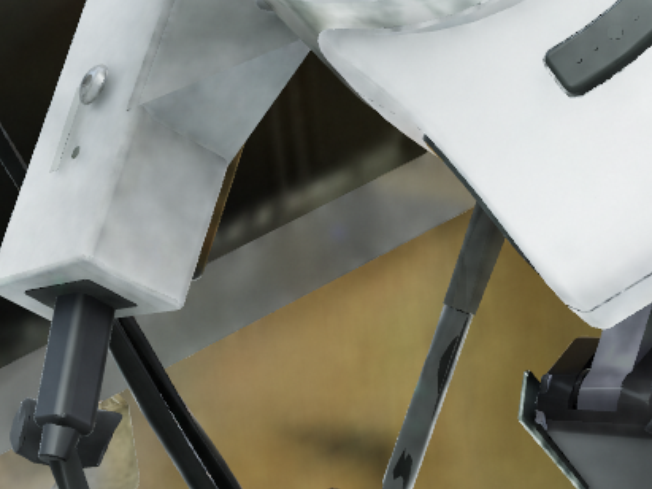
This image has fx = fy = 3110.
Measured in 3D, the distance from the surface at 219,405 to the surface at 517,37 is 37 cm.
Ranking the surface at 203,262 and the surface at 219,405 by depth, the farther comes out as the surface at 219,405.
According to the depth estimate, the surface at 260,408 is 86 cm from the camera.
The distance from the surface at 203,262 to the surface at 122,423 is 23 cm.
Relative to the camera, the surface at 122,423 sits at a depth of 80 cm.
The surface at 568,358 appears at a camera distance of 59 cm.
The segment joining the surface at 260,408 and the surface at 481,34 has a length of 38 cm.
